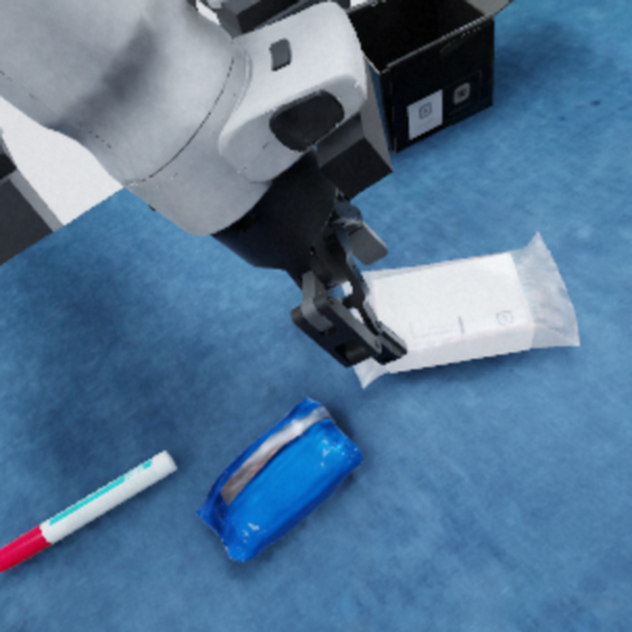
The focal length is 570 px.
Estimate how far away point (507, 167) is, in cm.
50.4
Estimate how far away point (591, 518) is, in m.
0.35
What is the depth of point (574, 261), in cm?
43.9
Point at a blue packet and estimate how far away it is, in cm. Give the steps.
Location: (293, 493)
Opposite edges: (218, 533), (337, 429)
Apparent size = sqrt((337 - 218)^2 + (533 - 429)^2) = 158 px
Real size: about 10.6 cm
Distance = focal length * real size / apparent size = 570 * 10.6 / 158 = 38.2 cm
